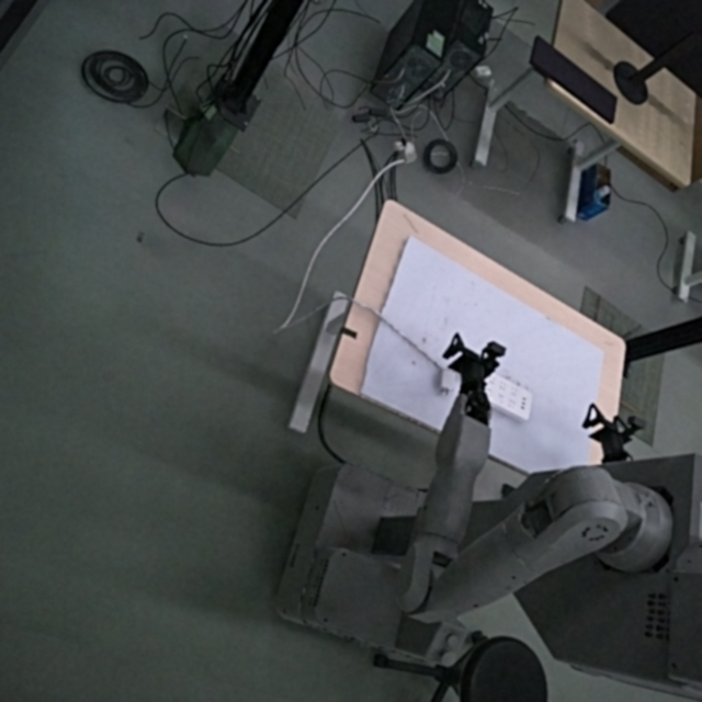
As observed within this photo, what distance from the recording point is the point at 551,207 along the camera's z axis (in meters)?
3.188

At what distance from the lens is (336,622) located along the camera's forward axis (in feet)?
5.757

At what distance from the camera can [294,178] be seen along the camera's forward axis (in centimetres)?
251.0

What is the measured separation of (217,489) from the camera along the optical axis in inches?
81.76

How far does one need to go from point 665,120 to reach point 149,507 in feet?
8.334

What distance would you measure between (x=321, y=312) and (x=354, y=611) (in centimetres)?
109.7

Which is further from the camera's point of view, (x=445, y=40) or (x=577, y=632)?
(x=445, y=40)

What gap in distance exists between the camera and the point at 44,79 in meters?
2.144

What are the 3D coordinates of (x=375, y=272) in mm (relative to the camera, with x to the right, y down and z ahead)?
(69, -218, 1774)

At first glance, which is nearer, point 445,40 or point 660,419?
point 445,40

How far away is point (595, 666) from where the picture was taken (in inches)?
43.84

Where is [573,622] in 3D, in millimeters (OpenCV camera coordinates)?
(415, 507, 1191)

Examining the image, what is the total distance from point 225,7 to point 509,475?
7.311 feet

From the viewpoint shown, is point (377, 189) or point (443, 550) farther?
point (377, 189)

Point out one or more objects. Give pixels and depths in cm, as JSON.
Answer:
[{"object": "stool", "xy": [499, 678], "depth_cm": 189.7}]

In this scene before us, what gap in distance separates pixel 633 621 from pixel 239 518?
4.310 ft

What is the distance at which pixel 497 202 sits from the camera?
301.8 cm

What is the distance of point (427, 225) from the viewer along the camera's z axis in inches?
75.02
